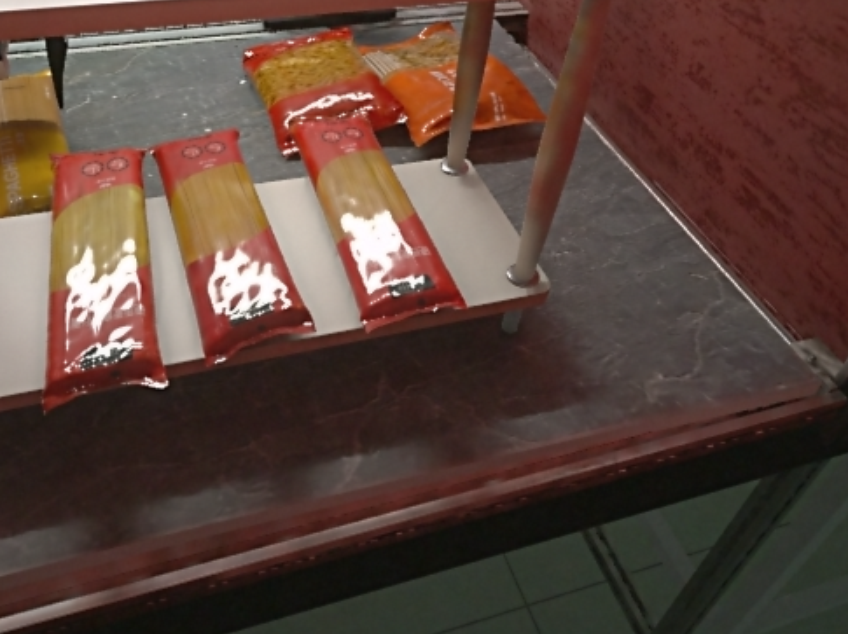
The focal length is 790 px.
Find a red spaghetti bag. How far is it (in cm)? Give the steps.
Location: (261, 292)
Edge pixels: (180, 256), (272, 232)
Apparent size = √((272 - 180)² + (256 - 232)²) = 95 px
Real size ≈ 7.7 cm
Depth = focal length · real size / apparent size = 790 · 7.7 / 95 = 64.0 cm
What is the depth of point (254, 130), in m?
0.93
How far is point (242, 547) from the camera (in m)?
0.57
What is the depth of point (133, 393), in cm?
63.8
